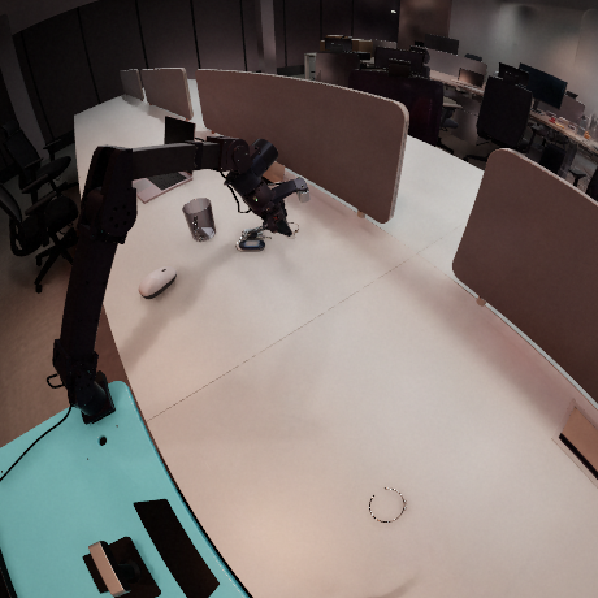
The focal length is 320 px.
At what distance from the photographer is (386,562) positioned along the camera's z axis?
0.327 metres

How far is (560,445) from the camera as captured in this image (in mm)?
400

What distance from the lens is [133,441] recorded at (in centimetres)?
46.2

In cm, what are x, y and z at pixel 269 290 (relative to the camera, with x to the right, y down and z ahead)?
(-6.2, -1.8, 67.4)

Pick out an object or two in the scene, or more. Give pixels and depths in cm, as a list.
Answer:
- white mouse (159, 282): 66.5 cm
- smoky glass mug (203, 229): 76.4 cm

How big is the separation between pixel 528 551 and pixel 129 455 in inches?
27.25

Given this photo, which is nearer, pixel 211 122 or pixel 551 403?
pixel 551 403

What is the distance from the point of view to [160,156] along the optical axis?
401mm

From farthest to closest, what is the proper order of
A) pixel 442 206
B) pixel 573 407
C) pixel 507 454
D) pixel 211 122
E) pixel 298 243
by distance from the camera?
pixel 211 122 → pixel 442 206 → pixel 298 243 → pixel 573 407 → pixel 507 454

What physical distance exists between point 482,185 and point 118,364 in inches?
65.02

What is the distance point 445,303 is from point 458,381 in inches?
7.38

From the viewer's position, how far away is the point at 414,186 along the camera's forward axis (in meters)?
0.965

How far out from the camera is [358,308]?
633 mm

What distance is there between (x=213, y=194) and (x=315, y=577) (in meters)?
1.013

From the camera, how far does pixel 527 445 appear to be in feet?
1.363

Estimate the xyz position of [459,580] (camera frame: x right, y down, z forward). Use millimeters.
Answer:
(235, 412, 289)

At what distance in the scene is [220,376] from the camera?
543 mm

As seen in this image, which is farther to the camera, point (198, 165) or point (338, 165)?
point (338, 165)
